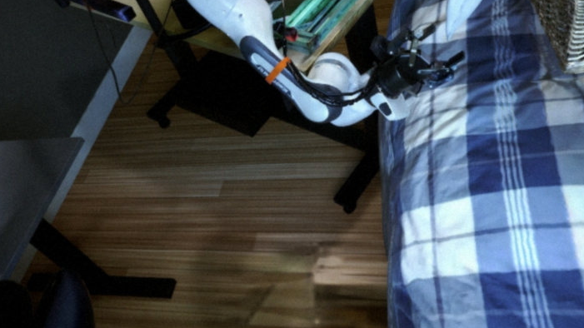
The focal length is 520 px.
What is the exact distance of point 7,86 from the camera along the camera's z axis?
2.105 m

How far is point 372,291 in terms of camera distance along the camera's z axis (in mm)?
1686

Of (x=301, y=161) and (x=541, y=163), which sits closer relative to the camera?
(x=541, y=163)

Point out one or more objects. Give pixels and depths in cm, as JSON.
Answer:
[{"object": "white bedding", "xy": [459, 8], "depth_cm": 100.7}]

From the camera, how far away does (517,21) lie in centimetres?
125.9

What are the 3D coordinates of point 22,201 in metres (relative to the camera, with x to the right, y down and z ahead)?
(-0.663, 0.091, 1.297)

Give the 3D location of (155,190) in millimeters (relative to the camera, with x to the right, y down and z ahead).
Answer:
(-585, 112, 2244)

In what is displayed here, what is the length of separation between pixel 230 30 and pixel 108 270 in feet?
4.270

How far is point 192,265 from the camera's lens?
1.945 metres

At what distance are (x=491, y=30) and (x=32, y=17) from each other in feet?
6.209

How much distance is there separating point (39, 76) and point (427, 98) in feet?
5.832

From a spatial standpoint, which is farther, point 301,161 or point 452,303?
point 301,161

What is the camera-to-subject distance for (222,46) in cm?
144.9

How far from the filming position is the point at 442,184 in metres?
1.040

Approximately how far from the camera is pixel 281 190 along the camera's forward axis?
205.7cm

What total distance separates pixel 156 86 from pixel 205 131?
514 millimetres

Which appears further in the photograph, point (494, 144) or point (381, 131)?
point (381, 131)

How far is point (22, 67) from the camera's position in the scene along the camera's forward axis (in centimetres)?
218.2
